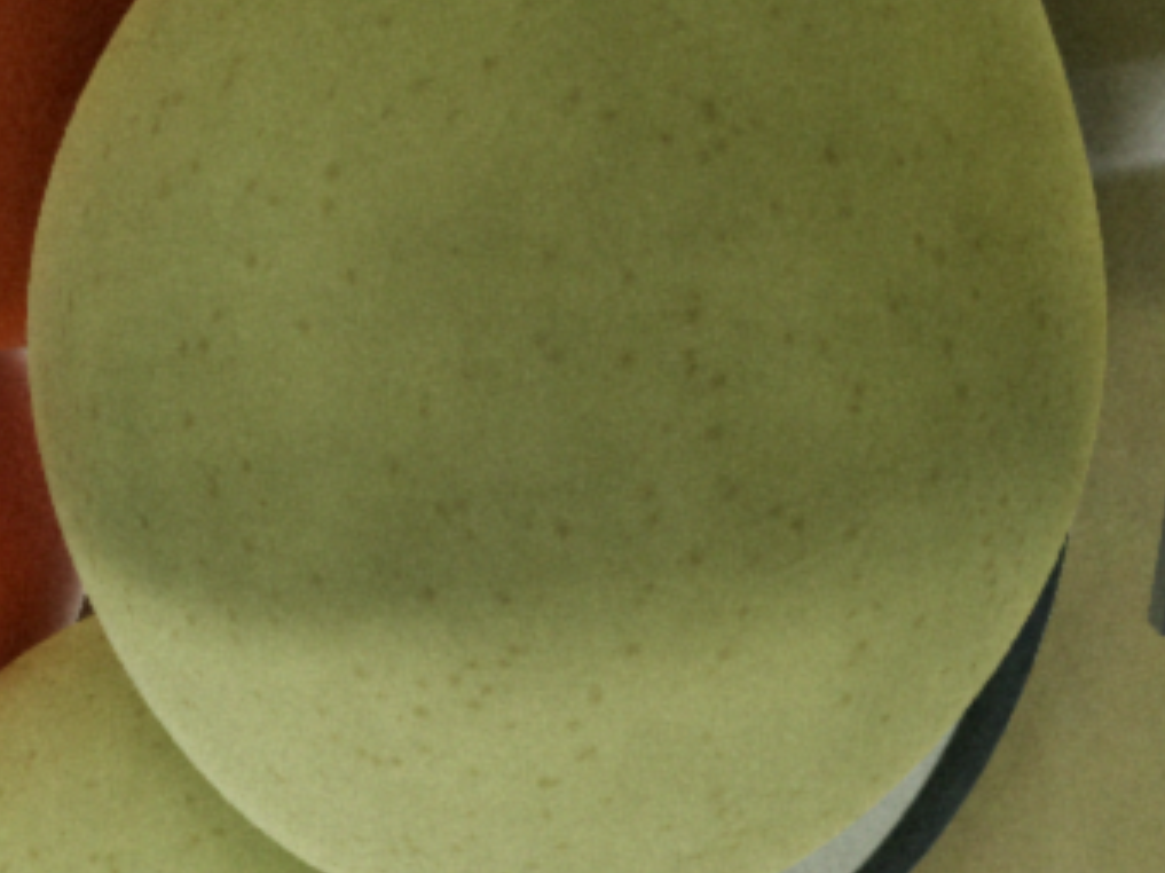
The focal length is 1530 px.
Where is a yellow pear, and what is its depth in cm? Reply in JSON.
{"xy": [369, 390], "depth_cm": 7.7}
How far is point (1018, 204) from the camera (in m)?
0.084
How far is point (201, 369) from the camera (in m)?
0.082
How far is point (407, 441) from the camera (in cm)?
7.7
